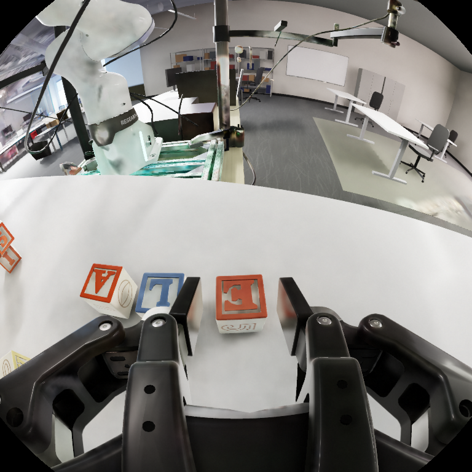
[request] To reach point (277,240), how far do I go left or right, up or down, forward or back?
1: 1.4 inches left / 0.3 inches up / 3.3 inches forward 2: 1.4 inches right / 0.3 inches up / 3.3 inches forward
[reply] 2
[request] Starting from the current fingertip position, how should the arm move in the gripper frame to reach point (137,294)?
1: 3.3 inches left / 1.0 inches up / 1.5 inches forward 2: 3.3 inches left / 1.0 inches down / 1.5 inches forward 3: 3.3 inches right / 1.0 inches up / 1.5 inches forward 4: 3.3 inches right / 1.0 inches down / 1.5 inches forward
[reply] 2
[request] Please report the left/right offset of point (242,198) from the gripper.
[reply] 0.2 inches right
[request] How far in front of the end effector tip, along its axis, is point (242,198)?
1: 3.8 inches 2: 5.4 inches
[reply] 2
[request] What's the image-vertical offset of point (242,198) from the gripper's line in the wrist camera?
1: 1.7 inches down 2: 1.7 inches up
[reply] 2
